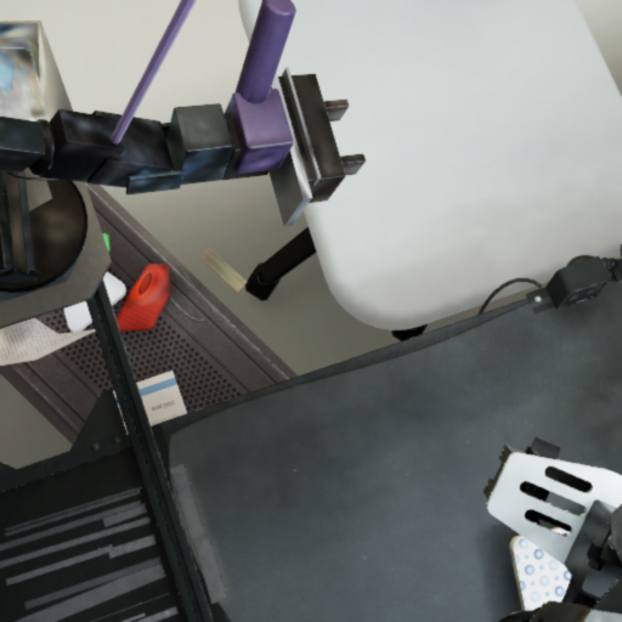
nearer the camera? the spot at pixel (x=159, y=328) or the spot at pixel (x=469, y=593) the spot at pixel (x=469, y=593)
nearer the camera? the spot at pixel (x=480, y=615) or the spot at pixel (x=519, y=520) the spot at pixel (x=519, y=520)
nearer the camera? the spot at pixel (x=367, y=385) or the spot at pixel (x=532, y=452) the spot at pixel (x=532, y=452)
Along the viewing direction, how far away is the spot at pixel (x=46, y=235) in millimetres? roughly 772 mm
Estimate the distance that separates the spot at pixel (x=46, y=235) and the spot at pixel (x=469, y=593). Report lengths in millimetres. roughly 491 mm
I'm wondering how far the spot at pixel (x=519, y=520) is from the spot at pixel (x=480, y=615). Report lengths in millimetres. roughly 304 mm
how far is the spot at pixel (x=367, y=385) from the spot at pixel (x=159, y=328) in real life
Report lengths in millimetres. roughly 263 mm
